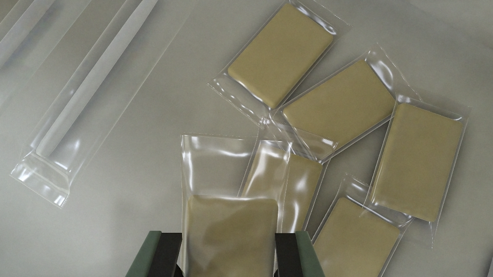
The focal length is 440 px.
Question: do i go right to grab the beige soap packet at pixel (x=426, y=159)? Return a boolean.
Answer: True

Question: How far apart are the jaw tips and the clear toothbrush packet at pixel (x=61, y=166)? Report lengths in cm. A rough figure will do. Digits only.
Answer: 11

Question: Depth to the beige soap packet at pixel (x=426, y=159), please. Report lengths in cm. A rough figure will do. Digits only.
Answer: 22

